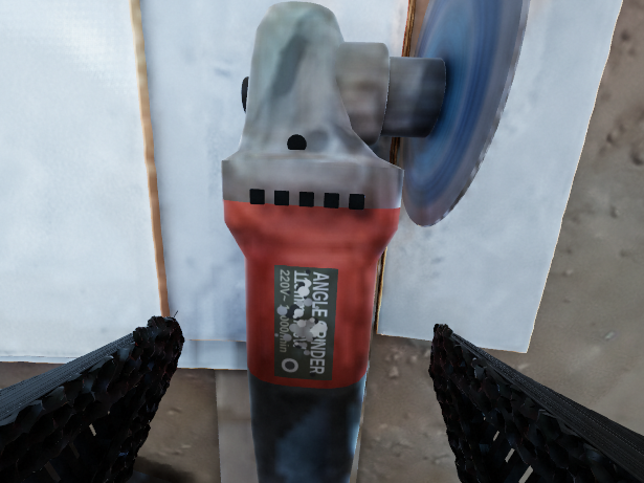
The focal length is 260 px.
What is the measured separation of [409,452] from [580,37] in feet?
1.05

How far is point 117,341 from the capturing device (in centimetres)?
7.3

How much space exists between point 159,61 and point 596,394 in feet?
1.31

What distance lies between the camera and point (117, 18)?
0.399ft

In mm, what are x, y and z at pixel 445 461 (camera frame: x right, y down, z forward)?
(114, 202, 241)

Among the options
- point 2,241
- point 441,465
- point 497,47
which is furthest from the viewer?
point 441,465

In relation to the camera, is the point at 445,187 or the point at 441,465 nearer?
the point at 445,187

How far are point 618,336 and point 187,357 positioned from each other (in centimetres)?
33.5

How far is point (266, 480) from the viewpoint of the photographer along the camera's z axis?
0.416 feet

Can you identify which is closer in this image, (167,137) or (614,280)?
(167,137)

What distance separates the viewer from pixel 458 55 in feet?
0.27

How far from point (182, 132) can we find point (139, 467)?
286 mm

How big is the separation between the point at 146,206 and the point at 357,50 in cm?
12.9

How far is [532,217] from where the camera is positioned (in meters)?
0.16

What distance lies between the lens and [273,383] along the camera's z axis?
10.9cm

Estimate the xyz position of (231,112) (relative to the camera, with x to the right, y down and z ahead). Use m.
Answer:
(-0.048, -0.069, 0.140)

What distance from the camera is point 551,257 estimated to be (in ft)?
0.54

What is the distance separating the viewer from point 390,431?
22.9cm

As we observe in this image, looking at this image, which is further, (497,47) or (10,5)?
(10,5)

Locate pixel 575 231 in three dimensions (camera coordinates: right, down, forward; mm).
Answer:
(182, -8, 185)

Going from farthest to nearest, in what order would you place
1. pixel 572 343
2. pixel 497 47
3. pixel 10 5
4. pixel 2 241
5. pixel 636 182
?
pixel 572 343, pixel 636 182, pixel 2 241, pixel 10 5, pixel 497 47

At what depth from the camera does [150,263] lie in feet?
0.50

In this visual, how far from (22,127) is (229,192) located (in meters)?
0.13
